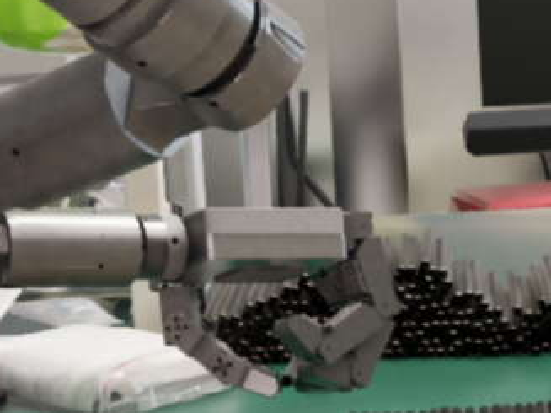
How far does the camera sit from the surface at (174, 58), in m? 1.2 metres
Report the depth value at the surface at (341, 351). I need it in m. 1.5 metres
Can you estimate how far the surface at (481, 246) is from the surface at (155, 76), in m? 1.2 metres
